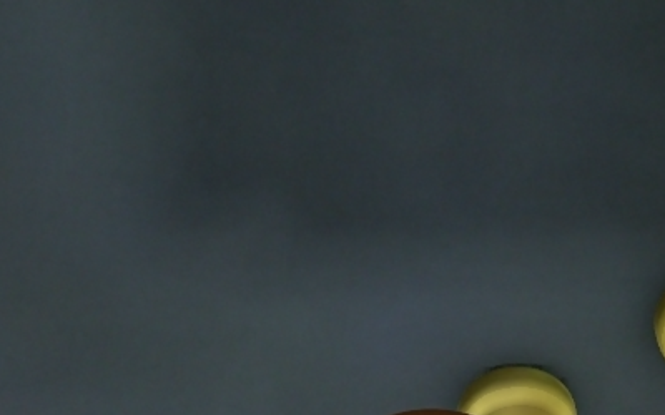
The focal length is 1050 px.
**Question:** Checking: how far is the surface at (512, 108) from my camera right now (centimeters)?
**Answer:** 16.0

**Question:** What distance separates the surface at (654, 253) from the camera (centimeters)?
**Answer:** 17.0

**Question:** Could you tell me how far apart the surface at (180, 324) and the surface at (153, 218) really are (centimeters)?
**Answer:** 2.2

